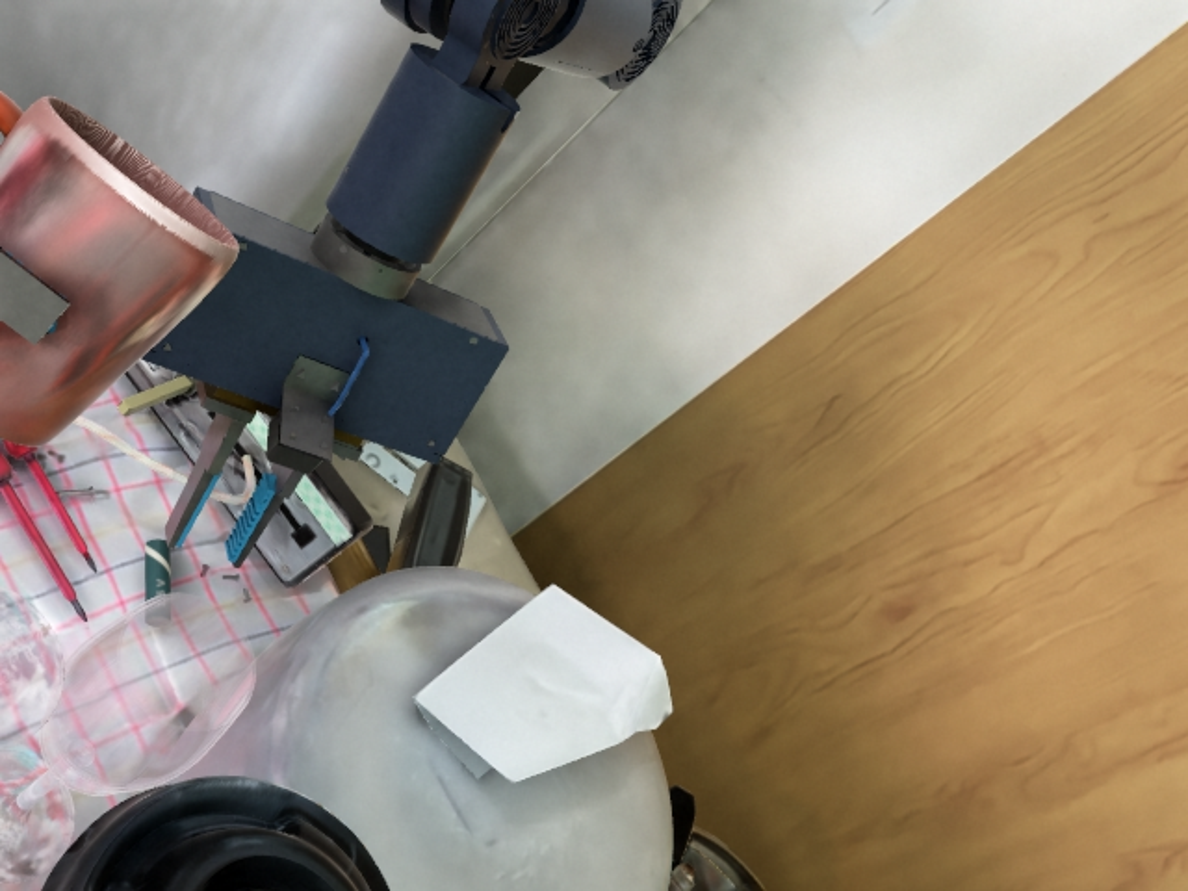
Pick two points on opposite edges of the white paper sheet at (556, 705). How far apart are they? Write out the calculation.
True span ≈ 7.7 cm
Edge pixels: (494, 629), (593, 751)
Span in the image = √((593 − 494)² + (751 − 629)²) = 157 px
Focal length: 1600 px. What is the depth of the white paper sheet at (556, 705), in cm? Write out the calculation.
Distance = focal length × true span ÷ span in the image = 1600 × 7.7 ÷ 157 = 78.5 cm
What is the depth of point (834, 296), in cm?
124.5
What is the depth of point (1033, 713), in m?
1.225
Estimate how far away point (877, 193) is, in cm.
120.5
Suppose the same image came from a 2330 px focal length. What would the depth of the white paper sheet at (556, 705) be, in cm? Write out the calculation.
Distance = focal length × true span ÷ span in the image = 2330 × 7.7 ÷ 157 = 114.3 cm
